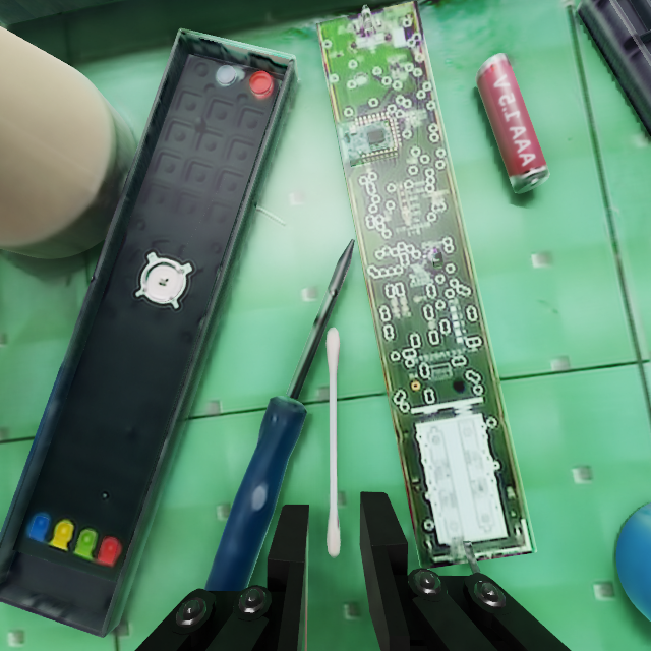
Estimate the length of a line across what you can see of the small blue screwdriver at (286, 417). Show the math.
Physical span ≈ 1.3 cm
Endpoints: (265, 410), (304, 423)
Span in the image = sqrt((304 - 265)^2 + (423 - 410)^2) = 41 px
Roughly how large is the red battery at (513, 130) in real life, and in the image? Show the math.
Physical span ≈ 4.5 cm
Endpoints: (488, 58), (533, 187)
Span in the image = sqrt((533 - 488)^2 + (187 - 58)^2) = 137 px
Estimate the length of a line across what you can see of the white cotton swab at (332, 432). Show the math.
Physical span ≈ 7.4 cm
Endpoints: (332, 327), (333, 558)
Span in the image = sqrt((333 - 332)^2 + (558 - 327)^2) = 231 px
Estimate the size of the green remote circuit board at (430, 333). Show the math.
Physical span ≈ 19.2 cm
Endpoints: (361, 11), (479, 561)
Span in the image = sqrt((479 - 361)^2 + (561 - 11)^2) = 563 px
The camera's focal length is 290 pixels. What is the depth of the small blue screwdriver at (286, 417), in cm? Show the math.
Depth = focal length * physical span / span in the image = 290 * 1.3 / 41 = 9.2 cm
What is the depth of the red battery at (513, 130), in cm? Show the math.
Depth = focal length * physical span / span in the image = 290 * 4.5 / 137 = 9.5 cm
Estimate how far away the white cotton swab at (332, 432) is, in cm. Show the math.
Depth = focal length * physical span / span in the image = 290 * 7.4 / 231 = 9.3 cm
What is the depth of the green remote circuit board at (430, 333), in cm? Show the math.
Depth = focal length * physical span / span in the image = 290 * 19.2 / 563 = 9.9 cm
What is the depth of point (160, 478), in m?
0.10
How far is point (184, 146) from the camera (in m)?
0.11
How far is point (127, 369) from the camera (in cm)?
10.4
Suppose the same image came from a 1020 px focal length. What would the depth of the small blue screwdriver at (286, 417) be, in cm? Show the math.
Depth = focal length * physical span / span in the image = 1020 * 1.3 / 41 = 32.3 cm
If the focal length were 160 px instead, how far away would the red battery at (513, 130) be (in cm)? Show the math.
Depth = focal length * physical span / span in the image = 160 * 4.5 / 137 = 5.3 cm
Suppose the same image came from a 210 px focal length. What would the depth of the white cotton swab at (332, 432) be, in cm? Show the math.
Depth = focal length * physical span / span in the image = 210 * 7.4 / 231 = 6.7 cm
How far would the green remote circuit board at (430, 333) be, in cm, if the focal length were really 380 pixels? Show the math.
Depth = focal length * physical span / span in the image = 380 * 19.2 / 563 = 13.0 cm
